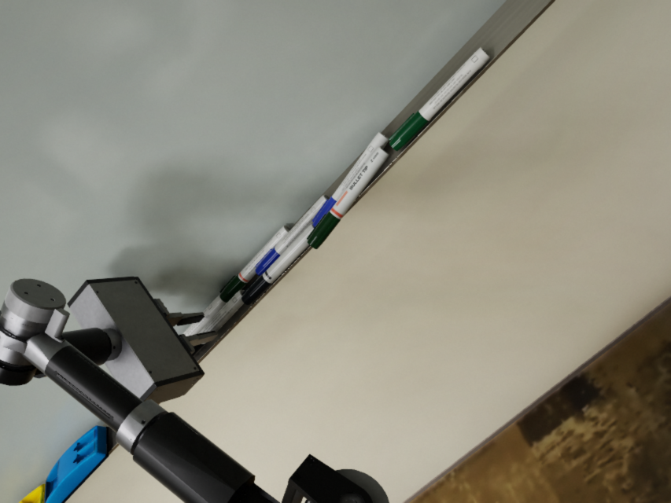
The range from the camera to the eraser at x=75, y=468 is 107.8 centimeters.
Of the spot at x=180, y=218 and the spot at x=12, y=3, the more distant from the viewpoint is the spot at x=180, y=218.
The depth of the marker at x=220, y=322 is 98.0 centimeters.
The spot at x=339, y=142 is at a depth of 88.5 centimeters.
A string stretched from the eraser at x=75, y=468 to the marker at x=220, y=322 would measure 32.8 centimeters.
Measured from the camera, the spot at x=285, y=57 is 78.4 centimeters away.
